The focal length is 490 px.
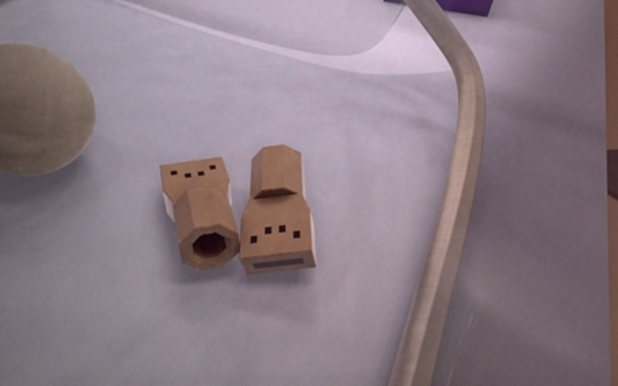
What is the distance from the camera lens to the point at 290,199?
0.143 m

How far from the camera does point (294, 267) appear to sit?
13.7 cm

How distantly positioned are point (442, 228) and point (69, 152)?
11.4 centimetres

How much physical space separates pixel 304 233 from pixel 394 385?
0.045 metres

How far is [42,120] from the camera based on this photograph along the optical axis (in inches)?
5.45

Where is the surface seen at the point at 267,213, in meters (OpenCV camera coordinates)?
(-0.012, 0.006, 0.141)

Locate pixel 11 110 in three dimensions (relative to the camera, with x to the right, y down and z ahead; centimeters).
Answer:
(-8.1, -2.3, 13.4)

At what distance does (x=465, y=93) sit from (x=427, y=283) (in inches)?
3.24

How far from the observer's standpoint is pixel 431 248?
0.456ft

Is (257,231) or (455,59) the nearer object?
(257,231)

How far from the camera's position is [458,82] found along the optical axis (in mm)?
185

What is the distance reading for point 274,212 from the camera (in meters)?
0.141

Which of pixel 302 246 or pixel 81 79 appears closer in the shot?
pixel 302 246

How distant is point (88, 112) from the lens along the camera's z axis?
15.2cm

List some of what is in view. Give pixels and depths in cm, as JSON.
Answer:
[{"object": "light-brown faceted block", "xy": [211, 243], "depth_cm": 14.3}]

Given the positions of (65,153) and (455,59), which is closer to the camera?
(65,153)

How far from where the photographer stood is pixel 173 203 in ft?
0.465
